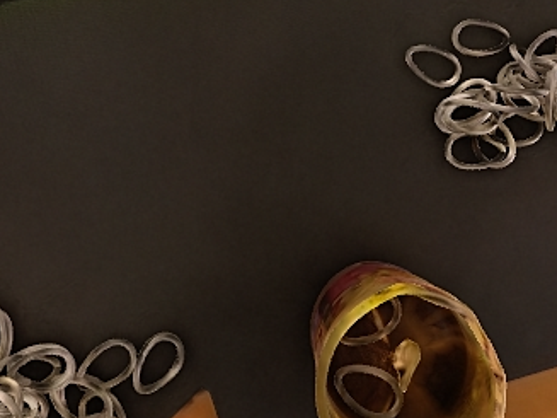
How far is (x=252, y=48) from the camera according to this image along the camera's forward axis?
238mm

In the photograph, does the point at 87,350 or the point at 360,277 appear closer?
the point at 360,277

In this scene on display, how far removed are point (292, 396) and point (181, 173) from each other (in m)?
0.123

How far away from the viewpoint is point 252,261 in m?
0.241

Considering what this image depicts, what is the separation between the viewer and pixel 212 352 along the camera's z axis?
24.3cm

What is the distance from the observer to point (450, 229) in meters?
0.236

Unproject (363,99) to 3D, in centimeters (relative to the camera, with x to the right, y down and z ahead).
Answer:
(4.6, -5.8, 23.6)

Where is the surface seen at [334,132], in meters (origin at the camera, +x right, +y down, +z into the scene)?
(0.030, -0.041, 0.237)

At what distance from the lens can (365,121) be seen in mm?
236

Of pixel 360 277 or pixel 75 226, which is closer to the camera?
pixel 360 277

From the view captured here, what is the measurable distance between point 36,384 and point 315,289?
0.451 feet

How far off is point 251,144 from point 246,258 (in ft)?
0.189

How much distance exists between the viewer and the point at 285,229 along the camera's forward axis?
9.45 inches

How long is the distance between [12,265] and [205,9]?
6.37 inches

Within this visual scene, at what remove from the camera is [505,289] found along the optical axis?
0.236 m

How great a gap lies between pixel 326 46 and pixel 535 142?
0.120 metres

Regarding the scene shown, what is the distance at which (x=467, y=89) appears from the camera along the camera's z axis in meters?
0.233

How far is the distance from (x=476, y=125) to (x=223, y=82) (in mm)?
132

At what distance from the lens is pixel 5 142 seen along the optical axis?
24.5 cm

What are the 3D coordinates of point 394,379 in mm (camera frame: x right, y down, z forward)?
(50, 69, 205)
